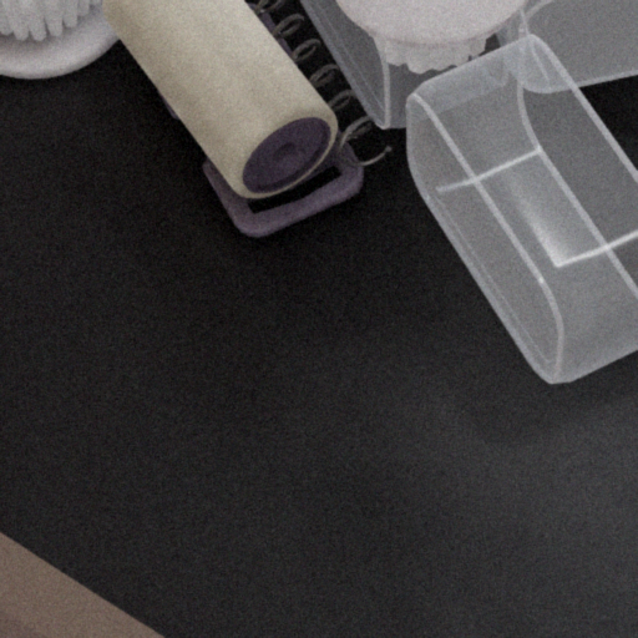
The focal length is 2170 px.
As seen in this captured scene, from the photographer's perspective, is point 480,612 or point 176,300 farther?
point 176,300

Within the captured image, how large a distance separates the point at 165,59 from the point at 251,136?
33mm

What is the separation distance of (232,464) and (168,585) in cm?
3.2

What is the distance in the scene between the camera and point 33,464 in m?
0.495

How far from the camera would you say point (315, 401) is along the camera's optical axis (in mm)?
499

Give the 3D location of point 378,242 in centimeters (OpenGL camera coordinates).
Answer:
(1.4, 1.8, -52.0)

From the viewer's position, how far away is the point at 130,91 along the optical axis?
0.545 m

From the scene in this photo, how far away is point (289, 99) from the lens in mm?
501

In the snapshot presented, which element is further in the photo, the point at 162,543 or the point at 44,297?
the point at 44,297

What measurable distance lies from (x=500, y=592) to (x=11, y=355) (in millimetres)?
128

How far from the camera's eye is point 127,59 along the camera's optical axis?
21.64 inches

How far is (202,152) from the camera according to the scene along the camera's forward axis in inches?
21.05

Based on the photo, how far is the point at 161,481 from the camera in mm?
491

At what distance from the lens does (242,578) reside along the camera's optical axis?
47.9 centimetres

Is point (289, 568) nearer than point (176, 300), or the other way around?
point (289, 568)

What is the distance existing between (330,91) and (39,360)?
0.101m

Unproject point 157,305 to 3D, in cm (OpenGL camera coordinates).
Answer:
(-3.8, 0.3, -51.4)

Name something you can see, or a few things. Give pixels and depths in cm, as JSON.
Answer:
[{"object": "cream lint roller", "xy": [254, 89], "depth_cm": 50.2}, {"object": "clear plastic container", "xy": [556, 216], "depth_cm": 47.1}]
